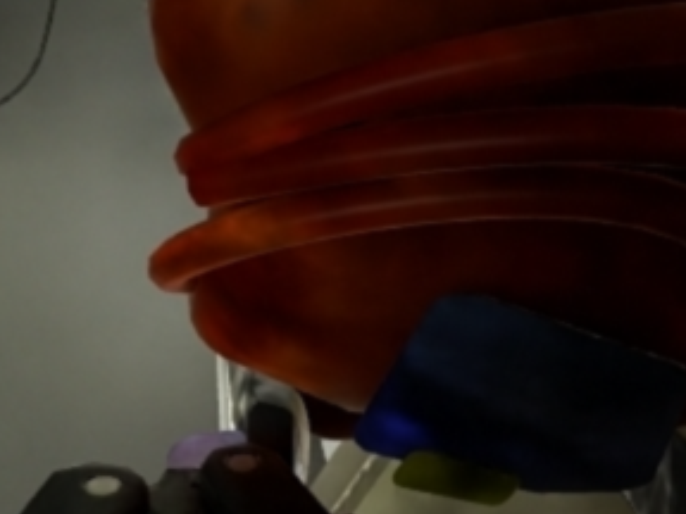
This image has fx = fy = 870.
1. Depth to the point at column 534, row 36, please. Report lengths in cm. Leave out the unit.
8.3
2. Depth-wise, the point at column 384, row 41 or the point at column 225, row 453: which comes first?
point at column 384, row 41
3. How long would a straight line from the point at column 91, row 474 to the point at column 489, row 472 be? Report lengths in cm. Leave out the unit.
5.5
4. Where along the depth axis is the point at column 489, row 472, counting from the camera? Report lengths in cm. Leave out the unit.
12.4
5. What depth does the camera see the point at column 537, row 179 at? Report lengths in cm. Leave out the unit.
9.1
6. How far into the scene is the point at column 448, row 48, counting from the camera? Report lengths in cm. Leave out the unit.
8.5
